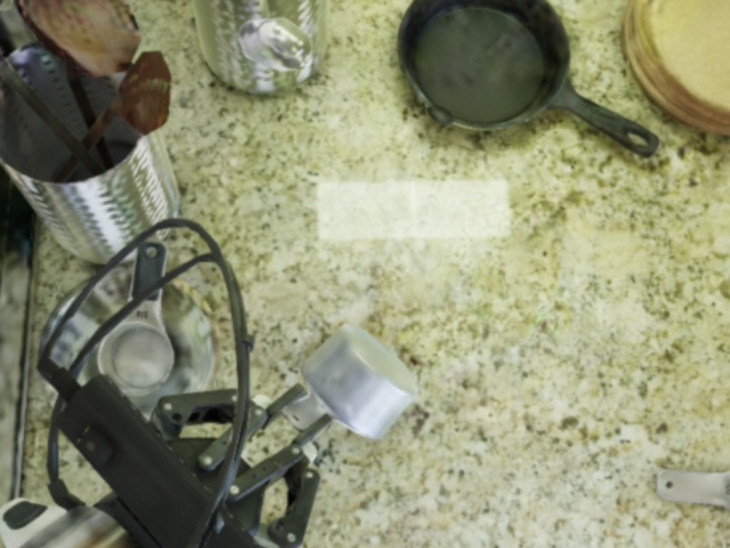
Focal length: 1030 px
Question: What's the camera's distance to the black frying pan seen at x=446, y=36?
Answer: Approx. 95.3 centimeters.

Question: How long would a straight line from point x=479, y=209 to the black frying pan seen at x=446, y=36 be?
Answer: Approx. 17.0 centimeters.

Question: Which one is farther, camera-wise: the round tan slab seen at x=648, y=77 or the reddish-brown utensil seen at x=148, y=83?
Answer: The round tan slab.

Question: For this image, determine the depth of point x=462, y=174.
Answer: Approx. 91.9 centimeters.

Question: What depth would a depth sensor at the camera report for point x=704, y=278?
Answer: Approx. 90.3 centimeters.

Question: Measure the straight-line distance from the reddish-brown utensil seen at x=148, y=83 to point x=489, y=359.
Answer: Approx. 36.5 centimeters.

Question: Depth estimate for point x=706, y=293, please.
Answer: Approx. 89.9 centimeters.

